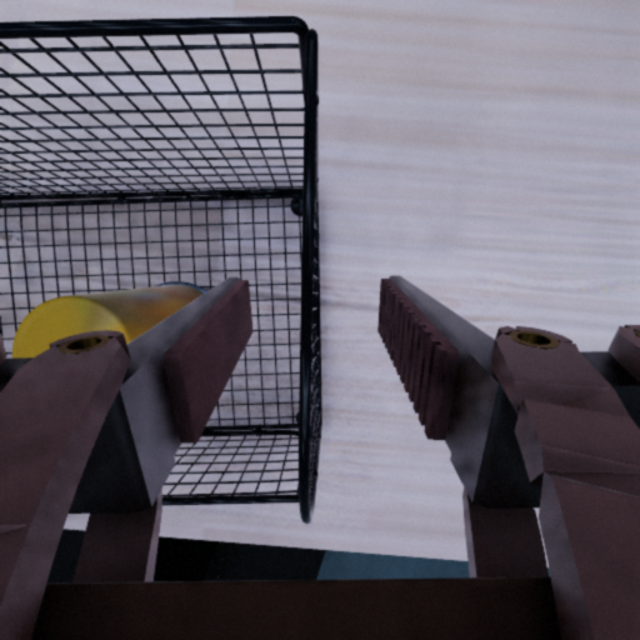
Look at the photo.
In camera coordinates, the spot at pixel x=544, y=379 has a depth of 1.3in.
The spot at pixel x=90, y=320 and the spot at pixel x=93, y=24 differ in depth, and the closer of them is the spot at pixel x=93, y=24.
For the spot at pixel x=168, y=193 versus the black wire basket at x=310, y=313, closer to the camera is the black wire basket at x=310, y=313.
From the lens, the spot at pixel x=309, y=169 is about 4.0in away.
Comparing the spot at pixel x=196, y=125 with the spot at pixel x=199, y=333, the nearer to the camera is the spot at pixel x=199, y=333.
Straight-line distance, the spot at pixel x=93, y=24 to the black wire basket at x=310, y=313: 4.6in.
